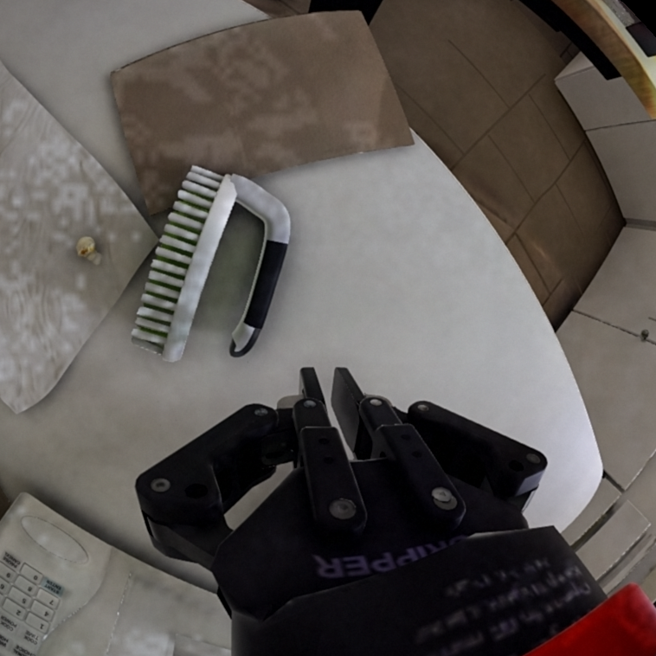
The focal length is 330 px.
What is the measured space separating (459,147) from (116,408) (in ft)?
3.678

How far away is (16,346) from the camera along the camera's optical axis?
0.523 ft

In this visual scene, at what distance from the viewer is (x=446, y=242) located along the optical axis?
0.203 m

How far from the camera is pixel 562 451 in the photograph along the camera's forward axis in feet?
0.957

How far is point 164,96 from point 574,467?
1.733 feet

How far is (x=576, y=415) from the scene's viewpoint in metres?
0.280

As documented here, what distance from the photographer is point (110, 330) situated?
179 millimetres

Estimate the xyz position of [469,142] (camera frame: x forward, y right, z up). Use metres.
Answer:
(0.913, 0.477, 0.607)

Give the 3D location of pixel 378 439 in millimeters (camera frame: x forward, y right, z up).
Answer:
(102, 17, -35)

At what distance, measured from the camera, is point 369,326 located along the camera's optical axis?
20.9cm

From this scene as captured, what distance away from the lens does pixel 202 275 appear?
5.88 inches

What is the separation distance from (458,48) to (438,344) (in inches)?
47.64

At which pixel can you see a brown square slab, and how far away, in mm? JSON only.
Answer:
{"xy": [215, 121], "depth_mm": 156}

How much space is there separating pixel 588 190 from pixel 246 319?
1.565 m

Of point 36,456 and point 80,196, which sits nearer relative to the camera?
point 80,196

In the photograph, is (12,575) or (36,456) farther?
(36,456)

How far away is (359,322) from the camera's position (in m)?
0.207
